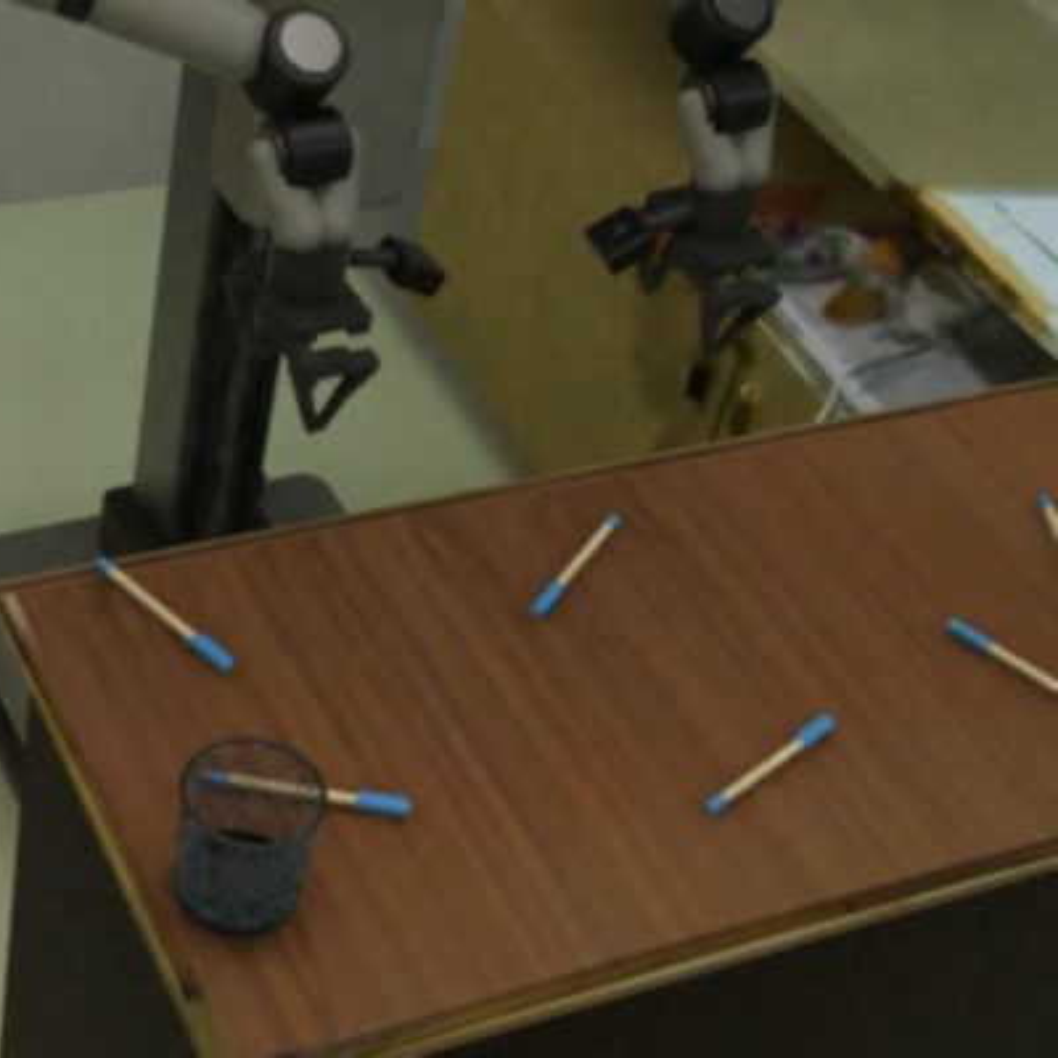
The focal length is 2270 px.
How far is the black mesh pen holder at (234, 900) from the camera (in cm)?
142.5
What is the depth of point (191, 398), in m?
2.261
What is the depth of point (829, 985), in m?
1.632
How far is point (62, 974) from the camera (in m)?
1.767
